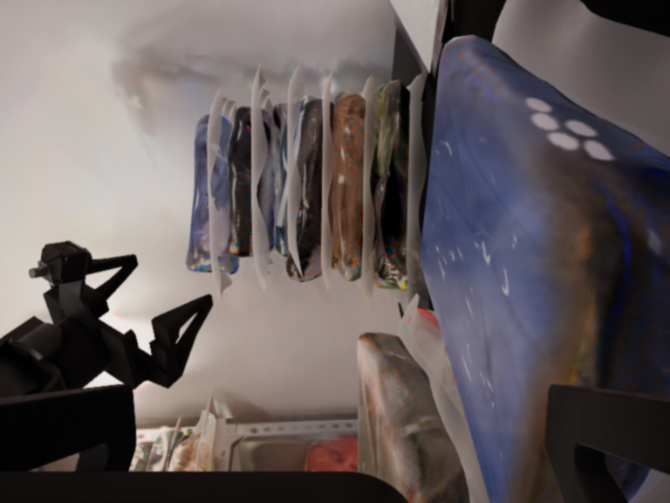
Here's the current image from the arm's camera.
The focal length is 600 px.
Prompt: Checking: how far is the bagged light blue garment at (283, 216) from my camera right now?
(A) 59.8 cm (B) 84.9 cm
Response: A

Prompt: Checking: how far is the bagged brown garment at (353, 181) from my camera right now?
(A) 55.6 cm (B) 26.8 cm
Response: A

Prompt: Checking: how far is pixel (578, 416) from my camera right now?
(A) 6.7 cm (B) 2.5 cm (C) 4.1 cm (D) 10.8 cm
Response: D

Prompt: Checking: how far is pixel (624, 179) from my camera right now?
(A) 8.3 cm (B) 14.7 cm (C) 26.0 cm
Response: B

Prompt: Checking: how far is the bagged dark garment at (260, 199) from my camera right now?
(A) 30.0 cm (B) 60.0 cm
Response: B

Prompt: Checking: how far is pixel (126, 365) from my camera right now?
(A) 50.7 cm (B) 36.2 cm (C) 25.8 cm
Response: A

